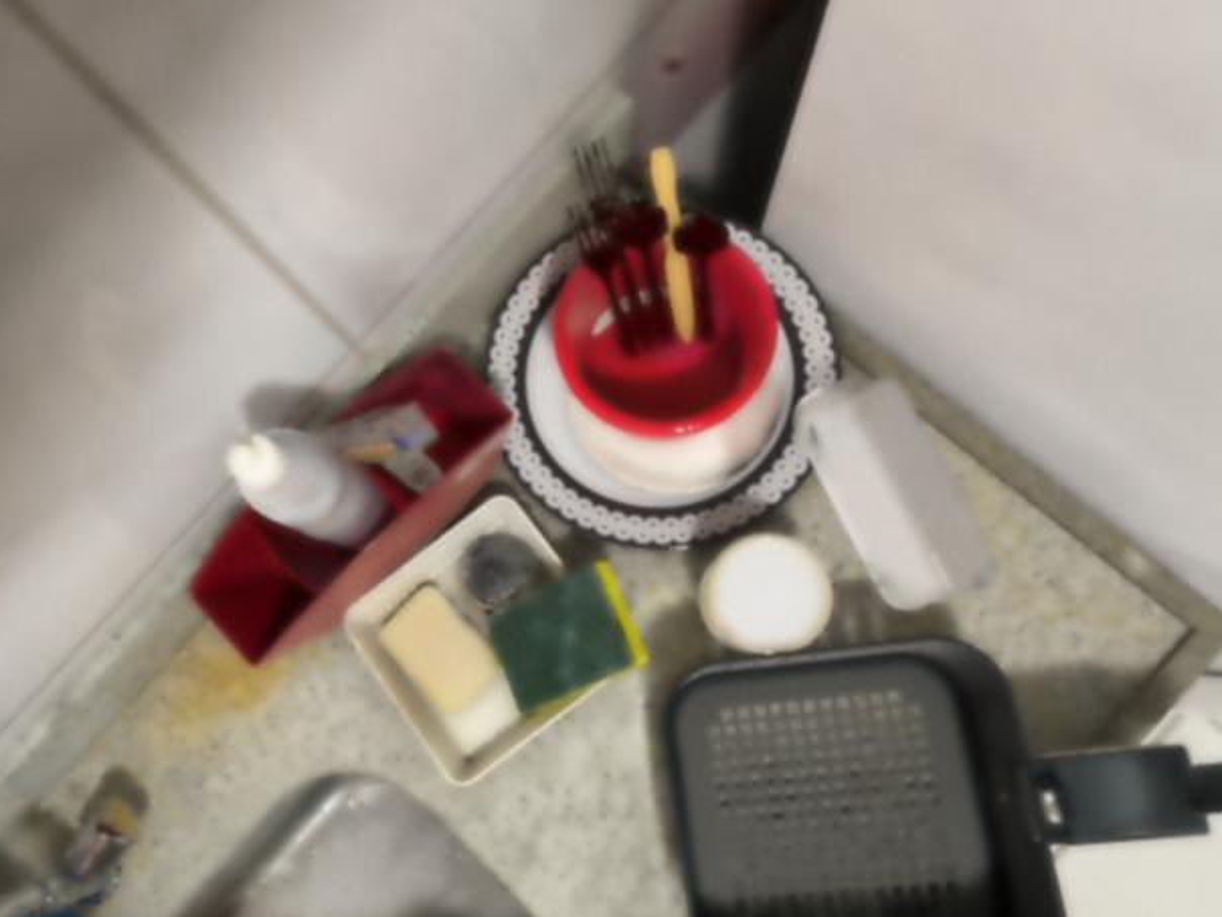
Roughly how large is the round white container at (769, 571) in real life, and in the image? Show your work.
Real span ≈ 8.2 cm
Opposite edges: (700, 593), (831, 593)
Span in pixels = 831 - 700 = 131 px
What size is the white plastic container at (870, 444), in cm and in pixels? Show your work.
Real span ≈ 16.6 cm
Opposite edges: (834, 380), (950, 600)
Span in pixels = √((950 - 834)² + (600 - 380)²) = 249 px
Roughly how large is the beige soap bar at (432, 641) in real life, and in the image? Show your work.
Real span ≈ 8.3 cm
Opposite edges: (400, 609), (479, 688)
Span in pixels = √((479 - 400)² + (688 - 609)²) = 112 px
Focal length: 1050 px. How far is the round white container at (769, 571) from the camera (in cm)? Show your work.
Distance = focal length · real span / span in pixels = 1050 · 8.2 / 131 = 65.7 cm
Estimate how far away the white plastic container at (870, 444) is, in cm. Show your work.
Distance = focal length · real span / span in pixels = 1050 · 16.6 / 249 = 70.0 cm
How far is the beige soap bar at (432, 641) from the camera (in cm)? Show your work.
Distance = focal length · real span / span in pixels = 1050 · 8.3 / 112 = 77.8 cm
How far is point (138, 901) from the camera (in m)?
0.804
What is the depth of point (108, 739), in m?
0.830
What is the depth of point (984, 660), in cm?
64.4
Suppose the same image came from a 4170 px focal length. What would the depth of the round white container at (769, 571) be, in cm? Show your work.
Distance = focal length · real span / span in pixels = 4170 · 8.2 / 131 = 261.0 cm
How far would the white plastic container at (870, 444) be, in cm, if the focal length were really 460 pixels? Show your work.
Distance = focal length · real span / span in pixels = 460 · 16.6 / 249 = 30.7 cm
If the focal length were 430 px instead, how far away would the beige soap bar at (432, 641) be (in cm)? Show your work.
Distance = focal length · real span / span in pixels = 430 · 8.3 / 112 = 31.9 cm
